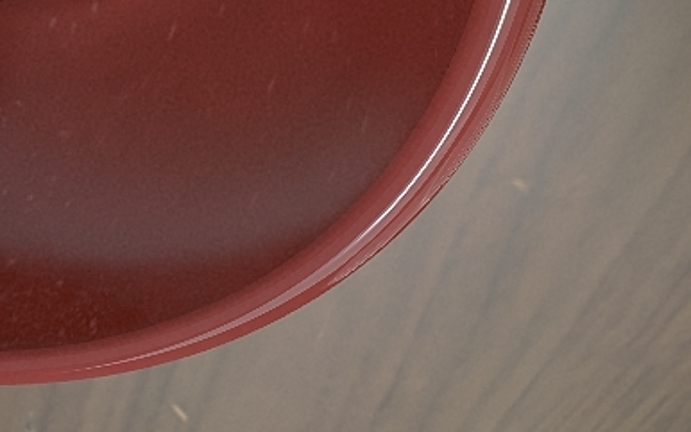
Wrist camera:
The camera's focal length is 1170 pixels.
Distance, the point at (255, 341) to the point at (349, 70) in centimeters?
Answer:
~10.0 cm
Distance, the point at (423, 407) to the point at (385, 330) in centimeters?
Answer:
~2.3 cm
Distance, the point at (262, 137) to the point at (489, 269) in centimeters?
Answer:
~7.2 cm
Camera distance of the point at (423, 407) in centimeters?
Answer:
~23.9 cm
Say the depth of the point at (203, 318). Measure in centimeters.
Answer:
~14.9 cm
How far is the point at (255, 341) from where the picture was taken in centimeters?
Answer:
~23.2 cm
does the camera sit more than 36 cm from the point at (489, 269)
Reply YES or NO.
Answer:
NO
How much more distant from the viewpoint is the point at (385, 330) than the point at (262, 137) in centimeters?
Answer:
~7.2 cm
